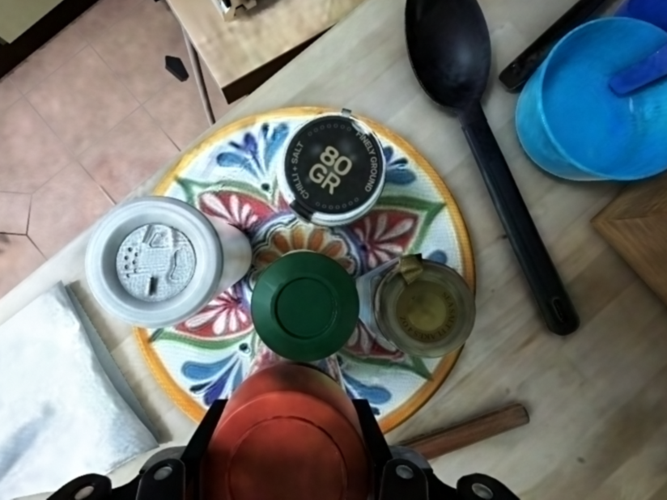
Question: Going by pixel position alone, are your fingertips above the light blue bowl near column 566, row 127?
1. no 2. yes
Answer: 1.

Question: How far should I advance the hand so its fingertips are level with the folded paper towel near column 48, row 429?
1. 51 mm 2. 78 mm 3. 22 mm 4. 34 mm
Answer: 2.

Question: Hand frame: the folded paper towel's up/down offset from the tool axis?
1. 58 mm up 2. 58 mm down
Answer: 2.

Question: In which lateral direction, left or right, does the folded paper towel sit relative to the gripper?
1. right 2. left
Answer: 2.

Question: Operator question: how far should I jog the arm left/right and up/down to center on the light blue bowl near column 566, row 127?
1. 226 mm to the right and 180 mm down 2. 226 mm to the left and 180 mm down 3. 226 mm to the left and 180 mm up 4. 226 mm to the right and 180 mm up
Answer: 4.

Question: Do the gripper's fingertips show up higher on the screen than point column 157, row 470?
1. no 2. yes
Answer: 2.

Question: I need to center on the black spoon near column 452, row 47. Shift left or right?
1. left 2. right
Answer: 2.

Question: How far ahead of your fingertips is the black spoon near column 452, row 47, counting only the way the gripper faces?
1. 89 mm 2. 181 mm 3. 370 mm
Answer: 1.

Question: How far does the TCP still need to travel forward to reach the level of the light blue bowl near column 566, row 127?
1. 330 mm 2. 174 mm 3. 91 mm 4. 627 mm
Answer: 3.

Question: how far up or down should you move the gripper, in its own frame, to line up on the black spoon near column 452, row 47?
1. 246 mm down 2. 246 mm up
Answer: 2.

